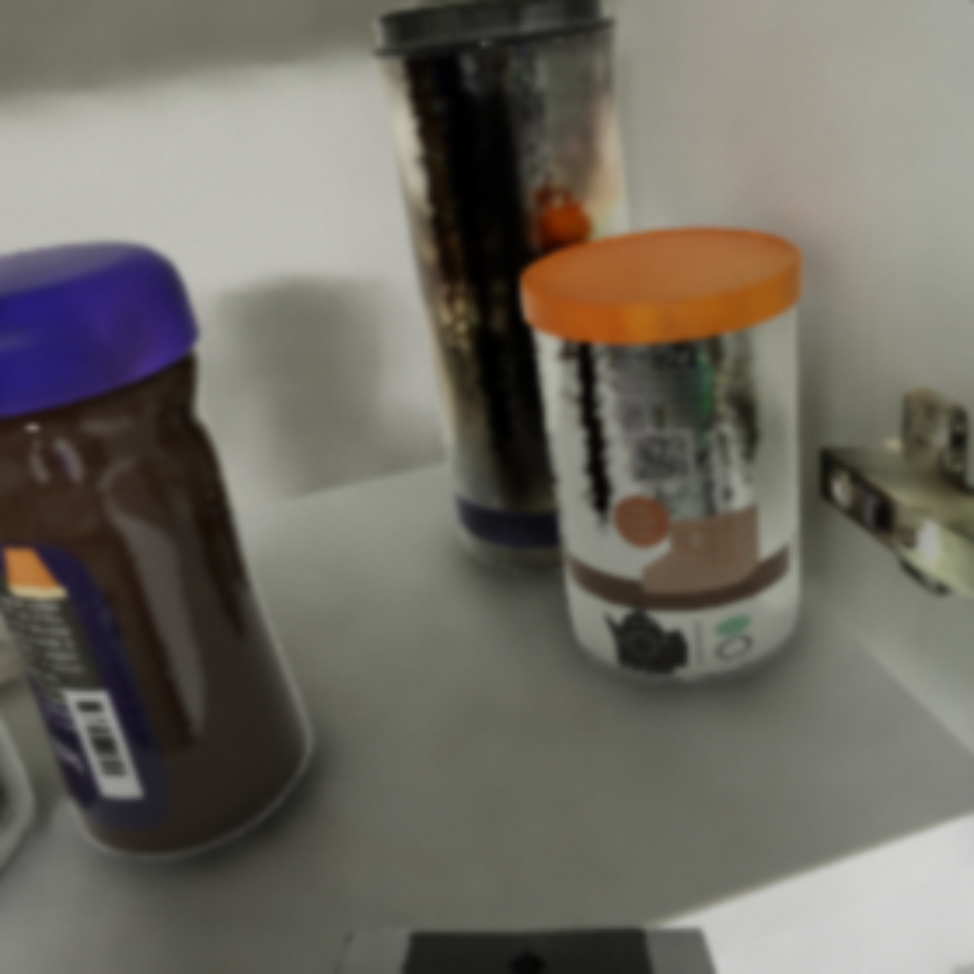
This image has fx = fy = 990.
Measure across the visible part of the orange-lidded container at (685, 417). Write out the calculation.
Physical size ≈ 6.8 cm
Opposite edges: (559, 512), (799, 489)
Size in the image = sqrt((799 - 559)^2 + (512 - 489)^2) = 241 px
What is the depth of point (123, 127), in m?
0.358
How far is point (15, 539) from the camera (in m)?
0.210
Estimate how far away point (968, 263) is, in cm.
21.1
